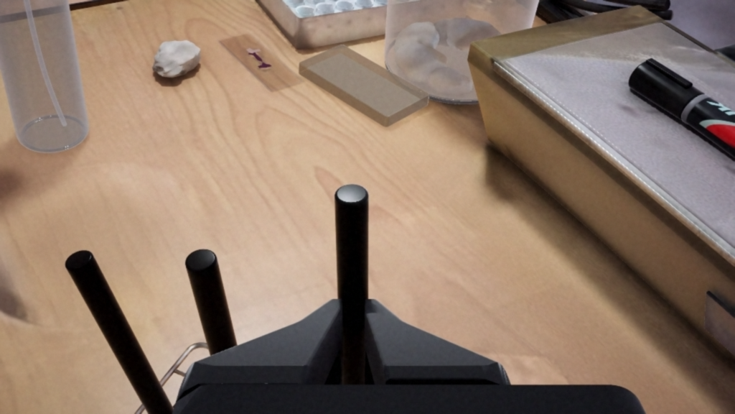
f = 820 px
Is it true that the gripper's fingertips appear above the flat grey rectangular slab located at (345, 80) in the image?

No.

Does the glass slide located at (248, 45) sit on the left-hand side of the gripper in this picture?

Yes

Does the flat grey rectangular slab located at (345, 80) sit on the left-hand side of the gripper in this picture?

Yes

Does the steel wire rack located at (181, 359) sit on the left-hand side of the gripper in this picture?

Yes

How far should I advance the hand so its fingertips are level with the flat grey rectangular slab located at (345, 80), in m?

The forward offset of the flat grey rectangular slab located at (345, 80) from the gripper's fingertips along the gripper's axis is 0.361 m.

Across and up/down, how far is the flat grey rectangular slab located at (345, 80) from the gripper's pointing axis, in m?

The alignment correction needed for the flat grey rectangular slab located at (345, 80) in the gripper's own frame is 0.011 m left and 0.030 m down.

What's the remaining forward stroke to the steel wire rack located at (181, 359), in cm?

The forward offset of the steel wire rack located at (181, 359) from the gripper's fingertips along the gripper's axis is 8.1 cm.

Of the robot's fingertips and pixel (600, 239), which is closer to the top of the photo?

Pixel (600, 239) is nearer the top of the photo than the robot's fingertips.

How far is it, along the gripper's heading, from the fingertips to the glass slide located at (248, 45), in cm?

The approach depth from the fingertips to the glass slide located at (248, 45) is about 40.9 cm.

